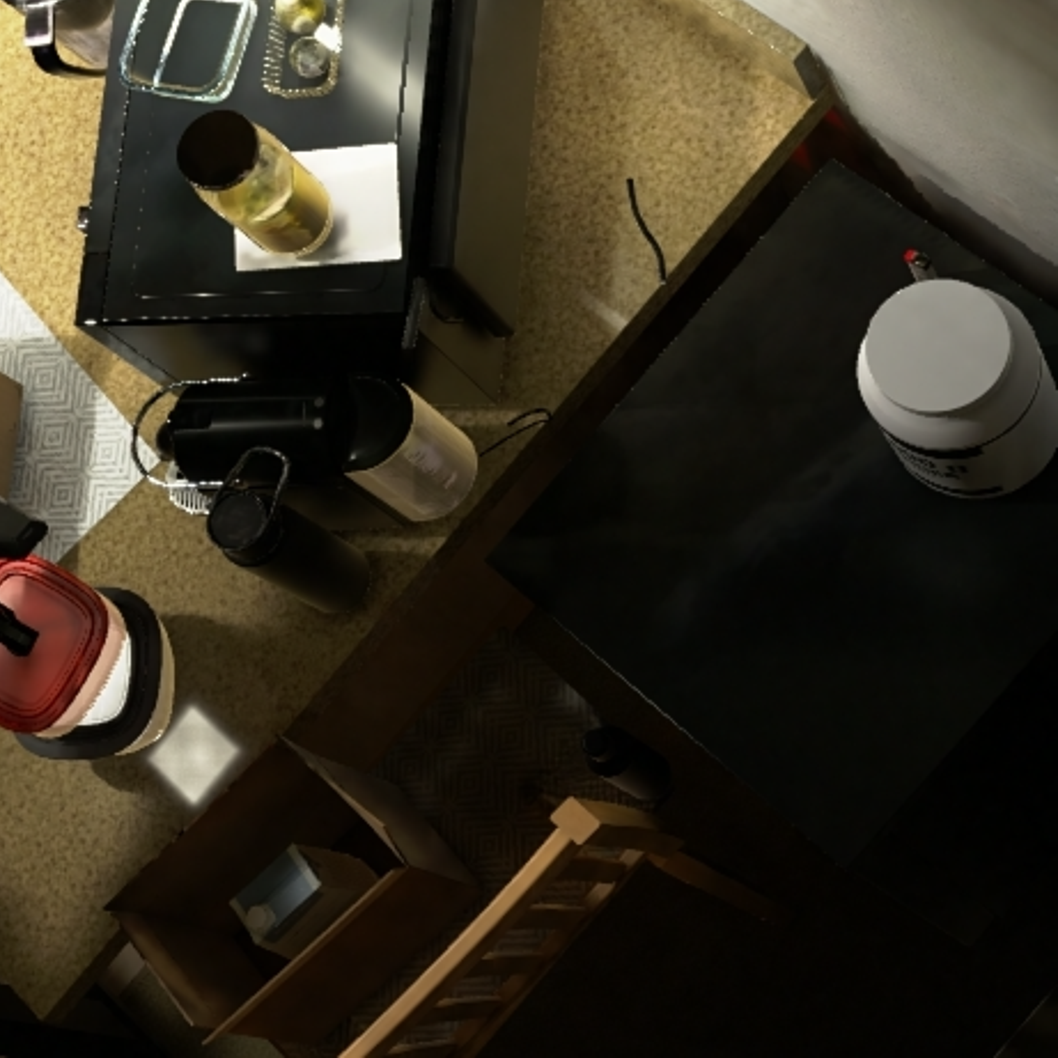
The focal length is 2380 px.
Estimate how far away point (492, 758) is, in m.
2.567
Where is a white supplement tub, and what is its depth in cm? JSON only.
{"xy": [946, 345], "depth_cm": 204.2}
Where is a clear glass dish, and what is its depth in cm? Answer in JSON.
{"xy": [200, 12], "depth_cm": 233.2}
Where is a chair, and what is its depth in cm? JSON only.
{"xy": [545, 870], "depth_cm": 209.7}
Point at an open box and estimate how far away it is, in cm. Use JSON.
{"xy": [249, 976], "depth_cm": 256.0}
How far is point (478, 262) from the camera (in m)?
2.279
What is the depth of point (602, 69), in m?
2.487
